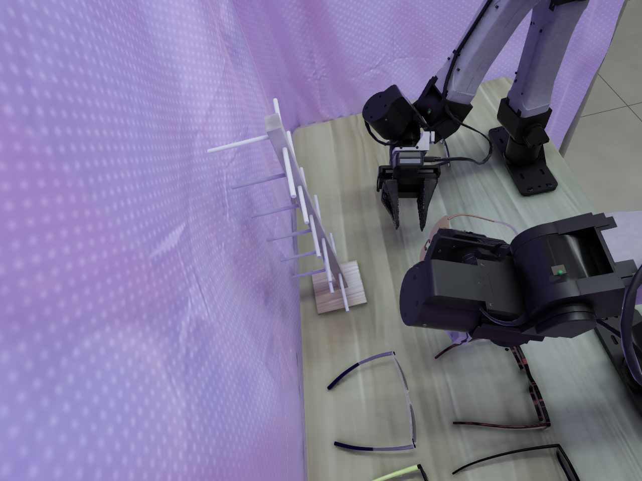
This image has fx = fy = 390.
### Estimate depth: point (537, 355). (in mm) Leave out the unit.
616

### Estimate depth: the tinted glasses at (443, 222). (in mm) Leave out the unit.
537

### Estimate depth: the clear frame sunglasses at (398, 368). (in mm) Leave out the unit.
612

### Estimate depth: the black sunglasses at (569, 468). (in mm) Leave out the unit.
519

